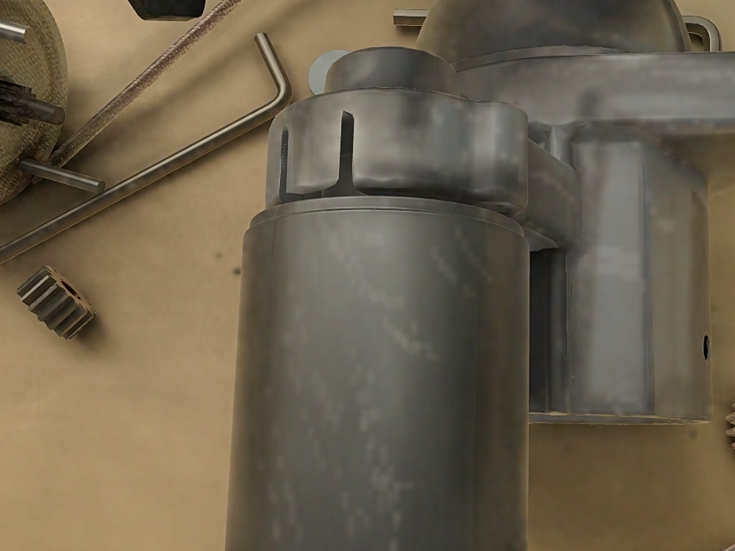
The estimated depth of the hex key at (x=159, y=168) from the camera is 26 centimetres.
The estimated depth of the spot at (x=457, y=233) from the camera is 12 centimetres.
The estimated depth of the spot at (x=410, y=77) from the camera is 14 centimetres.
The estimated depth of the spot at (x=272, y=268) from the camera is 13 centimetres.
The estimated depth of the spot at (x=561, y=209) from the camera is 15 centimetres.
The estimated depth of the spot at (x=475, y=415) from the camera is 12 centimetres.
